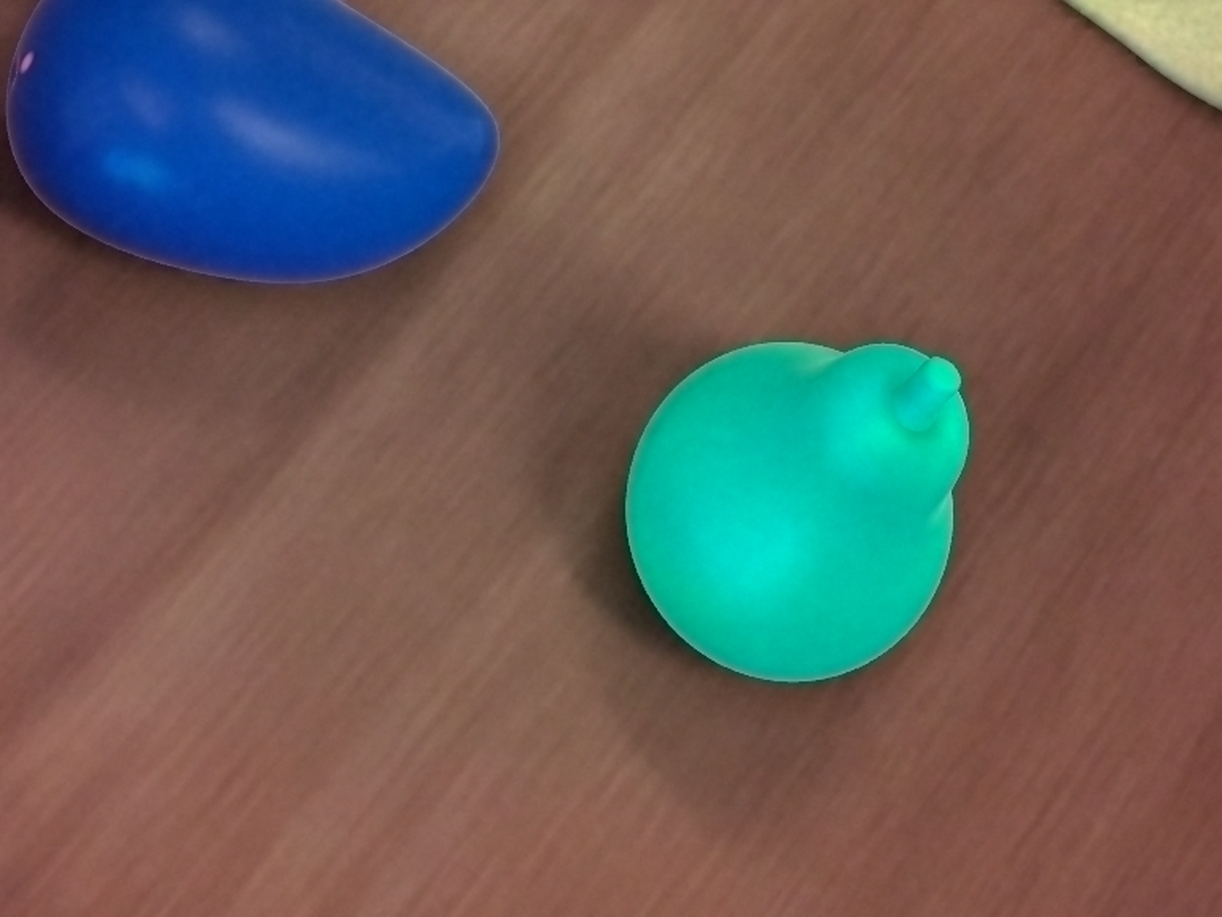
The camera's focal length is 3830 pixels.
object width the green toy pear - 40 mm
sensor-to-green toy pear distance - 452 mm
